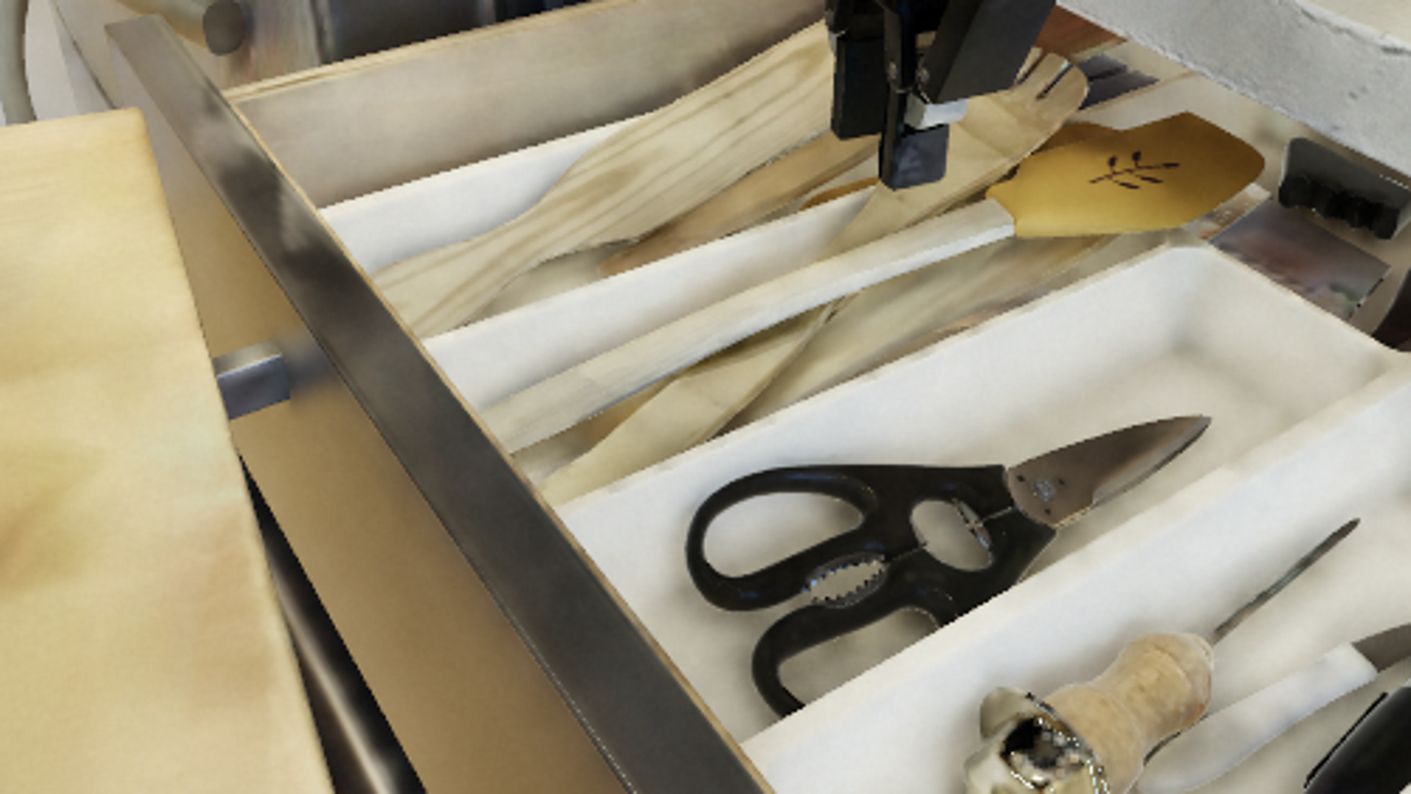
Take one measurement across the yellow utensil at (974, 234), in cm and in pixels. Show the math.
True size ~ 28.1 cm
Edge pixels: (544, 380), (1245, 143)
Apparent size = sqrt((1245 - 544)**2 + (380 - 143)**2) = 740 px
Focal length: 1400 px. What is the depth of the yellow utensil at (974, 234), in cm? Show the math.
Distance from the camera = focal length * true size / apparent size = 1400 * 28.1 / 740 = 53.2 cm
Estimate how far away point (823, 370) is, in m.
0.482
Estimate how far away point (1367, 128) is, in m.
0.425
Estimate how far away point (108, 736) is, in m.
0.215
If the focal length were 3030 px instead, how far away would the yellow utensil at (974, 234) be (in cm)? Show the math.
Distance from the camera = focal length * true size / apparent size = 3030 * 28.1 / 740 = 115.1 cm
